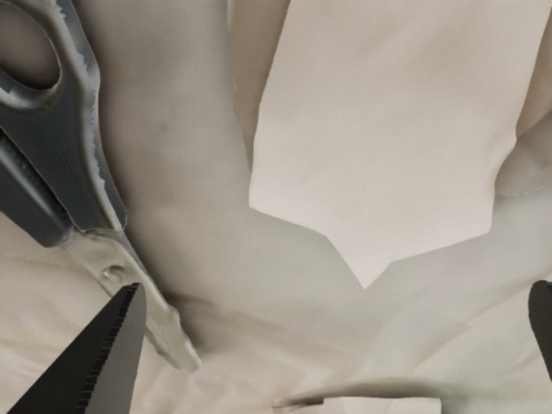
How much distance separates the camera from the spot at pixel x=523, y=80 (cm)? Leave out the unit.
10
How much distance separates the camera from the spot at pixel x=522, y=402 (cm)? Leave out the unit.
22
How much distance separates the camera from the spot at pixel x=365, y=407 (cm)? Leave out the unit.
21
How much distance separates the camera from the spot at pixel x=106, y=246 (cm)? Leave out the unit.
16
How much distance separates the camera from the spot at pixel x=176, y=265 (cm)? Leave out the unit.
17
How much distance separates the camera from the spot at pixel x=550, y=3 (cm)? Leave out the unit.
10
